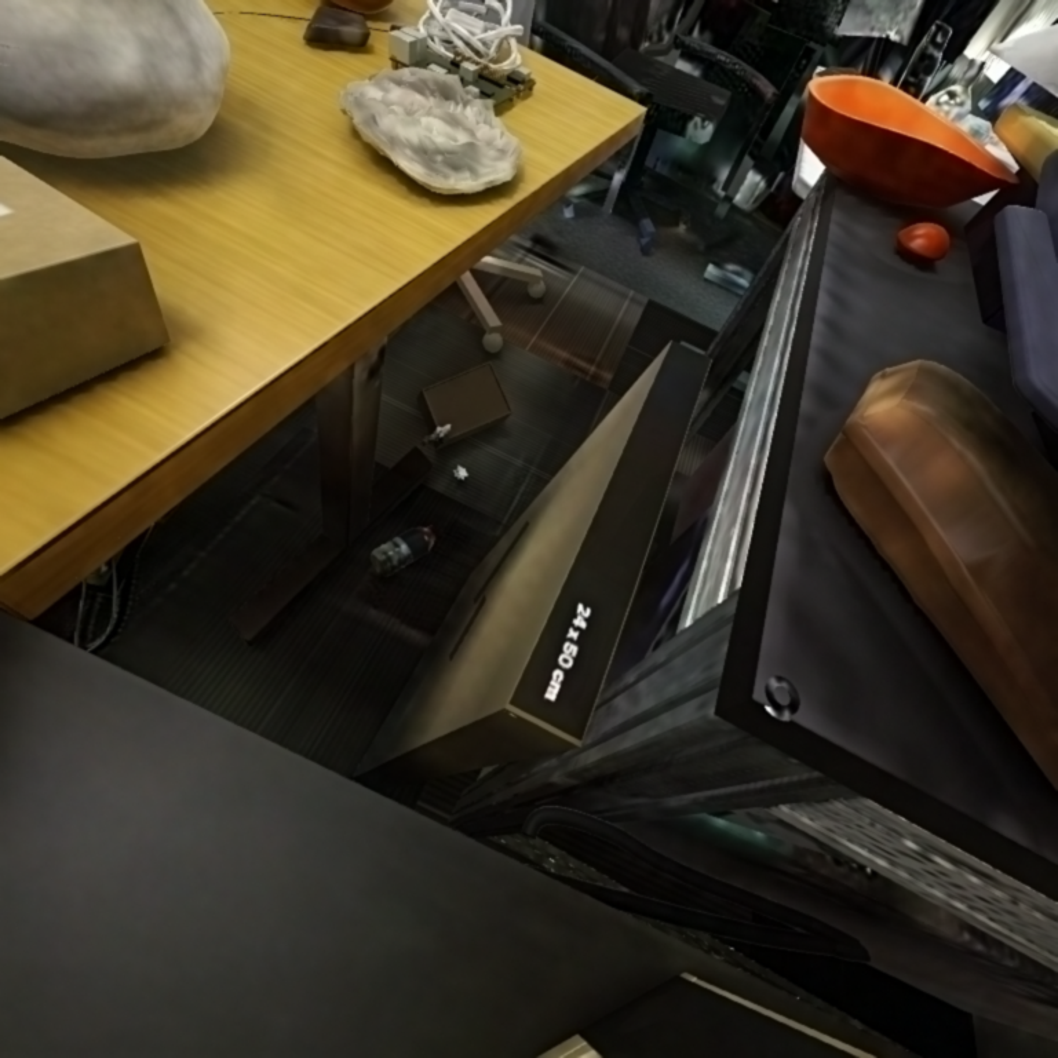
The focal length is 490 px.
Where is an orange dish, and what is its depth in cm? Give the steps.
Location: (911, 164)
Endpoints: (807, 96), (975, 197)
Size in pixels = sqrt((975 - 807)**2 + (197 - 96)**2) = 196 px
True size ~ 15.1 cm
Depth = focal length * true size / size in pixels = 490 * 15.1 / 196 = 37.8 cm
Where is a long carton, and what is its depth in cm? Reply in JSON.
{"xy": [553, 645], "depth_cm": 29.9}
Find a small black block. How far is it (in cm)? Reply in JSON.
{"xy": [356, 33], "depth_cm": 45.4}
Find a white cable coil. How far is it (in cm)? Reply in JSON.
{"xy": [480, 36], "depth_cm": 51.0}
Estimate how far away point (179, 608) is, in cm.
87.8
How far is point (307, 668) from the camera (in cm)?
88.0
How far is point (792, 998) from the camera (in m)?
0.172
